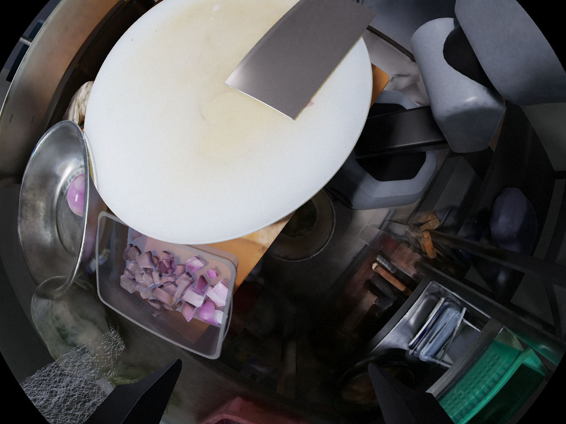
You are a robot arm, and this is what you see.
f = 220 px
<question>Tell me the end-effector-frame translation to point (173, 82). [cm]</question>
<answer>13.1 centimetres left, then 22.6 centimetres up, then 13.4 centimetres forward.</answer>
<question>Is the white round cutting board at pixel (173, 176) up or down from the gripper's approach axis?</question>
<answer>Up.</answer>
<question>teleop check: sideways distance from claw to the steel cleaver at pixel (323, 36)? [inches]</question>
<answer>2.0 inches right.</answer>
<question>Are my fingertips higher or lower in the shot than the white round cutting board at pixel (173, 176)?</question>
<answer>Lower.</answer>
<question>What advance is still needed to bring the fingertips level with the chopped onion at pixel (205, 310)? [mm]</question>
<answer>225 millimetres.</answer>
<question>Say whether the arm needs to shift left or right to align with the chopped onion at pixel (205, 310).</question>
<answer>Left.</answer>
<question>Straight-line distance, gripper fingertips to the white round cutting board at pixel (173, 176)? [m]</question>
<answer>0.208 metres.</answer>
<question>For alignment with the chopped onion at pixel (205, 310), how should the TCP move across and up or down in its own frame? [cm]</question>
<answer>12.2 centimetres left, then 9.9 centimetres down.</answer>
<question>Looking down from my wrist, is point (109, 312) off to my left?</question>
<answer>Yes.</answer>
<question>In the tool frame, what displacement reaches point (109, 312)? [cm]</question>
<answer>34.6 centimetres left, then 14.0 centimetres down, then 21.7 centimetres forward.</answer>
